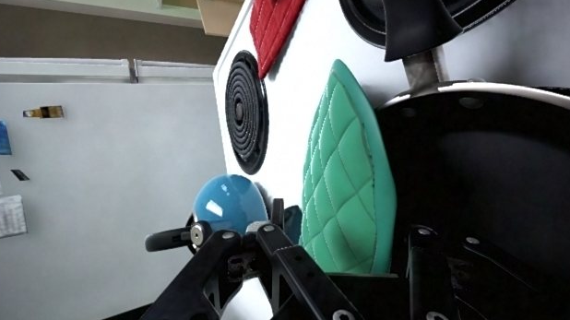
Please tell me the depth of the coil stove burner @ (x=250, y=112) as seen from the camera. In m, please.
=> 0.465 m
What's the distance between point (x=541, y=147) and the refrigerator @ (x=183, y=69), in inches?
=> 36.9 in
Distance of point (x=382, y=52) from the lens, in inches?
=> 8.2 in
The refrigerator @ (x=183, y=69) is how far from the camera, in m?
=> 0.870 m
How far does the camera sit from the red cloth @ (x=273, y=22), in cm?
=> 34.7 cm
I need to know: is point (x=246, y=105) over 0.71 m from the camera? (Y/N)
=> N
